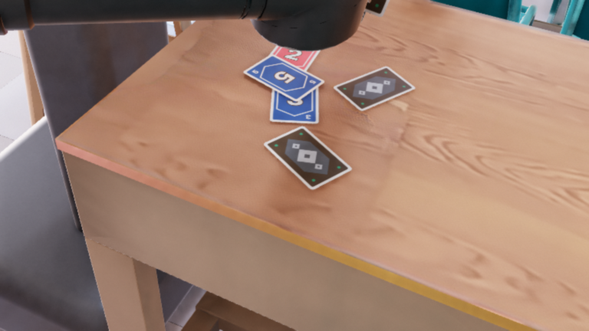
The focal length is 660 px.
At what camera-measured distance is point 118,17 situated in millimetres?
371

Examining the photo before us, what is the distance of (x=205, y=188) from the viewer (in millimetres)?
647

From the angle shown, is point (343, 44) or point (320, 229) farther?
point (343, 44)

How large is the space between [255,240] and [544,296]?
10.58 inches

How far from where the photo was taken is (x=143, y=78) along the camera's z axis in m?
0.77

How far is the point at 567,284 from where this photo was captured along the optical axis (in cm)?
58.1

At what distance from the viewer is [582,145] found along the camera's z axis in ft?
2.36

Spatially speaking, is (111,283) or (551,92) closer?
(551,92)

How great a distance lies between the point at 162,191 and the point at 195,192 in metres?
0.04

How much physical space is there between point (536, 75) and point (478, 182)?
22.2 centimetres

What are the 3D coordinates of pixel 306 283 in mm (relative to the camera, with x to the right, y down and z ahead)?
(12, 117, 653)

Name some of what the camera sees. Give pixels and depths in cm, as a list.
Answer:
- blue card [287, 110]: 73.7 cm
- dark brown card [302, 155]: 68.4 cm

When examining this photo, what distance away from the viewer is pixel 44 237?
1.16 metres

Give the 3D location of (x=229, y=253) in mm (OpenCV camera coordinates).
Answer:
(-67, 90, 680)

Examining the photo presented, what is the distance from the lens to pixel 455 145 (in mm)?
711

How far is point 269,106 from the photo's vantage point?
74.4 centimetres

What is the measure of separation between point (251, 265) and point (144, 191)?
0.13 meters

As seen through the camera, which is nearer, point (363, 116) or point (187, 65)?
point (363, 116)
